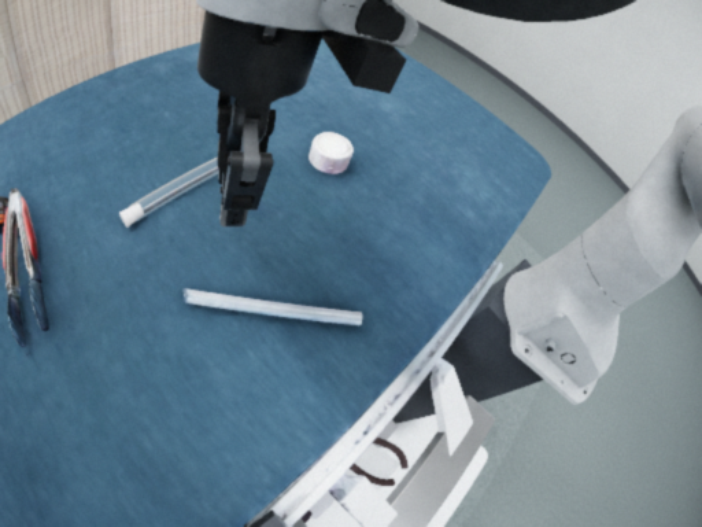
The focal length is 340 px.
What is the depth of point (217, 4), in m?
0.125
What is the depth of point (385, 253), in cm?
42.4
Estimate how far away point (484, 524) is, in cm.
89.4
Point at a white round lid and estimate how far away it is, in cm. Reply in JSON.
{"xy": [325, 154], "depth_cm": 44.2}
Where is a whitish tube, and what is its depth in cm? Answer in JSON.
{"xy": [295, 312], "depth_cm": 33.5}
